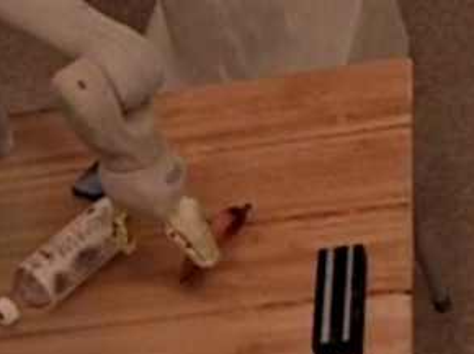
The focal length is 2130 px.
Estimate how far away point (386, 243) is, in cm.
259.0
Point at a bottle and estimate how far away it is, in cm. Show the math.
Position in the image: (35, 289)
Opposite edges: (50, 239), (83, 279)
Apparent size = sqrt((83 - 50)^2 + (279 - 239)^2) = 52 px
Actual size: about 6.4 cm
Depth = focal length * actual size / apparent size = 2130 * 6.4 / 52 = 262.2 cm
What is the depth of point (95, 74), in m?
2.322
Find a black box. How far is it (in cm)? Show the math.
Position in the image: (334, 266)
Opposite edges: (315, 302), (365, 304)
Apparent size = sqrt((365 - 315)^2 + (304 - 302)^2) = 50 px
Actual size: about 5.9 cm
Depth = focal length * actual size / apparent size = 2130 * 5.9 / 50 = 251.3 cm
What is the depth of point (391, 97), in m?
2.802
